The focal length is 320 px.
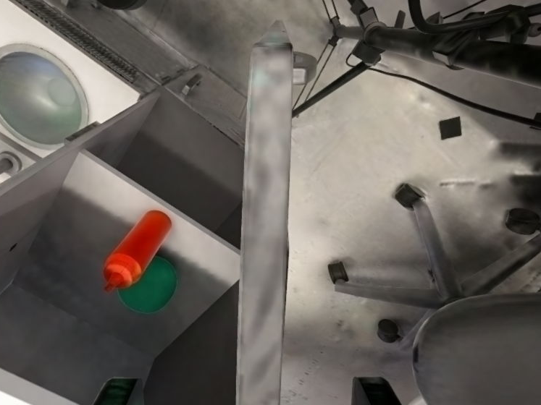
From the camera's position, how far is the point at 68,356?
42.4 centimetres

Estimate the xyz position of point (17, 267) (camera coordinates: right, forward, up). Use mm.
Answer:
(-338, 398, -85)

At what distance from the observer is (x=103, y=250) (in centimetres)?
39.1

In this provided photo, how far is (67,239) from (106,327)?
165 mm

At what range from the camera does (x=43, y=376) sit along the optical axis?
15.40 inches

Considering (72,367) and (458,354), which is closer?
(72,367)

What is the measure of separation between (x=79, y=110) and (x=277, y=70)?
0.575 m

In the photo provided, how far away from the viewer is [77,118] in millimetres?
511

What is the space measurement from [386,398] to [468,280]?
1.139m

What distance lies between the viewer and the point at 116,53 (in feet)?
1.629

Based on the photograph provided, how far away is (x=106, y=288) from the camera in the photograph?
268 millimetres

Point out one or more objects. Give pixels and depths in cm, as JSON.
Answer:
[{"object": "office chair", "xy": [513, 388], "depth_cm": 70.7}, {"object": "toy sink bowl", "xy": [45, 101], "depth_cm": 50.7}]

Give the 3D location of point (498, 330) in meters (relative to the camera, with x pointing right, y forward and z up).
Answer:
(0.404, 0.623, -0.225)

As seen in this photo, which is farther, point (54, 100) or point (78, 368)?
point (54, 100)

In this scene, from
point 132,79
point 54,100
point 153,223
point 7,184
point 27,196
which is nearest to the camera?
point 7,184

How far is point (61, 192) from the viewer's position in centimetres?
34.7

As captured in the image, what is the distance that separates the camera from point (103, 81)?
0.434 meters

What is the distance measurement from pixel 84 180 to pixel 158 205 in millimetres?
87
